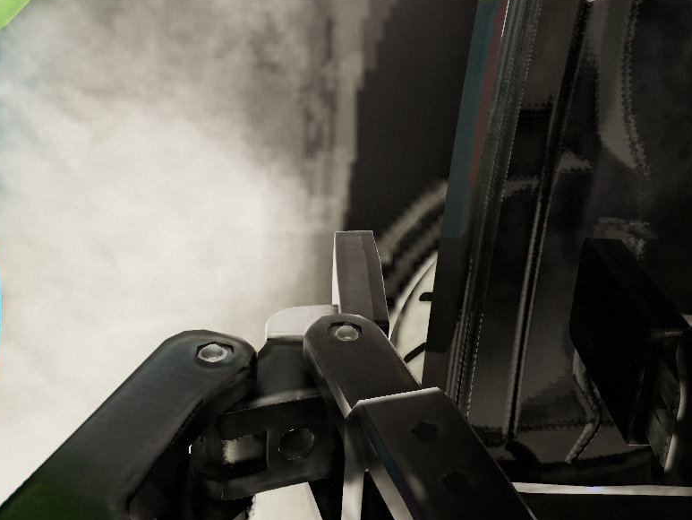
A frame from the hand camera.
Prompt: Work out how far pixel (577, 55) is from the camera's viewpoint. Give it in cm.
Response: Depth: 19.0 centimetres.

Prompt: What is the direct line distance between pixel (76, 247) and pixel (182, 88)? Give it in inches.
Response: I'd say 1.6 inches.

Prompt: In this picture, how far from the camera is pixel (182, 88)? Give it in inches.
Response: Its depth is about 6.7 inches.

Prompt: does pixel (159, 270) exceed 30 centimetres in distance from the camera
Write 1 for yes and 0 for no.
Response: 0

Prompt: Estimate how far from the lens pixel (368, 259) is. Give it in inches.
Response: 6.0 inches, roughly.

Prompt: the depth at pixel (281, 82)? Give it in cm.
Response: Close to 17.6 centimetres.

